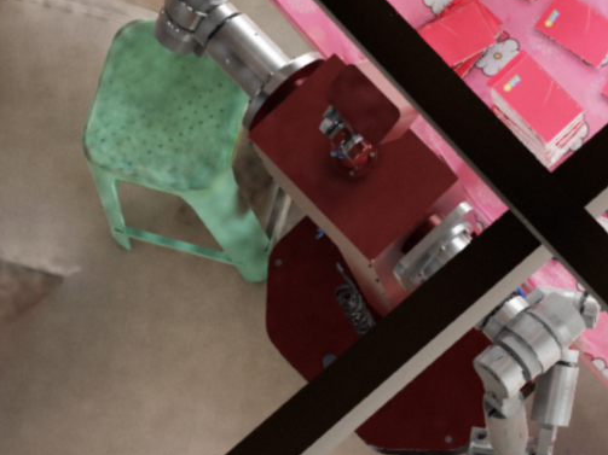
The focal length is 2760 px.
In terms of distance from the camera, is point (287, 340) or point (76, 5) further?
point (76, 5)

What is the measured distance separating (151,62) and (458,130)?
2213mm

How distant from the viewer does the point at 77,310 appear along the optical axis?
5434 mm

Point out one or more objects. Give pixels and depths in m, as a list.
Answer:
- green plastic stool (145, 92): 4.916 m
- red notebook (592, 33): 4.557 m

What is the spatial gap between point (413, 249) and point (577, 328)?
0.260 m

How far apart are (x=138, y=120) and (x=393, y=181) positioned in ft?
3.559

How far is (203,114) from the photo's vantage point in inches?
192.72

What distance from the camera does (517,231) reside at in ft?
9.133

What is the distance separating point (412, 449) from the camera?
16.313 ft

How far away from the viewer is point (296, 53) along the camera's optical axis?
5.489 metres

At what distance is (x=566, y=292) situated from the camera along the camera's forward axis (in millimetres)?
4133

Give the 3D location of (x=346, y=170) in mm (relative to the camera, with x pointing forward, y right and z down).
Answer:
(3920, 60, -81)

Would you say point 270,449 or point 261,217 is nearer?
point 270,449

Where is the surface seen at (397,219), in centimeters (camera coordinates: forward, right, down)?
(390.4, 13.2, -1.2)

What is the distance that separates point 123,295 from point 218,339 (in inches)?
8.27

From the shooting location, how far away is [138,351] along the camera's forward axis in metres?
5.402

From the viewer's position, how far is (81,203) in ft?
17.974

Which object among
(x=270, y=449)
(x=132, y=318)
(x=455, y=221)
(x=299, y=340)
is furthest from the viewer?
(x=132, y=318)
